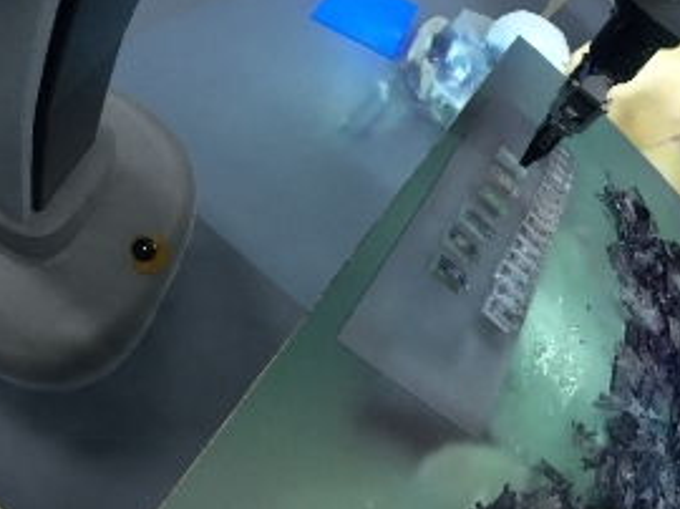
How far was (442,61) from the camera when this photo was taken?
150.9 centimetres

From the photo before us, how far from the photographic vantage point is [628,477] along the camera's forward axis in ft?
1.25

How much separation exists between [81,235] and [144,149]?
0.658 ft

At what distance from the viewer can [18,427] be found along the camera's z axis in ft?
2.52

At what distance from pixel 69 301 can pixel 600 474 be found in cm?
68.9

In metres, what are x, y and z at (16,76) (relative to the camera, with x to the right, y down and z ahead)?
(-0.290, -0.149, 0.368)

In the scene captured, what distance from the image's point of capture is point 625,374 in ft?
1.40

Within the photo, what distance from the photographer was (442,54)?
152.7cm

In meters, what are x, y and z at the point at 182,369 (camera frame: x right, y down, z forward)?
(-0.311, 0.228, 0.957)

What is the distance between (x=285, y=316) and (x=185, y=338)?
0.750 feet

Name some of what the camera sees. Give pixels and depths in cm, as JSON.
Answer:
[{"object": "grey board", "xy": [439, 333], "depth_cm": 36.8}]

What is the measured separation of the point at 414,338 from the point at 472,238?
11.8cm

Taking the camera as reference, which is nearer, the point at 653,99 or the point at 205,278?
the point at 205,278

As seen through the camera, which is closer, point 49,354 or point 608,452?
point 608,452

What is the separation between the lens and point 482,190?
0.46m

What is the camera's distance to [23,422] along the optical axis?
77.8 centimetres

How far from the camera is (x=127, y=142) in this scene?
0.81 meters

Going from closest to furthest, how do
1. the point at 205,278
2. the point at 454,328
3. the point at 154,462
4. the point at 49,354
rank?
the point at 454,328
the point at 49,354
the point at 154,462
the point at 205,278
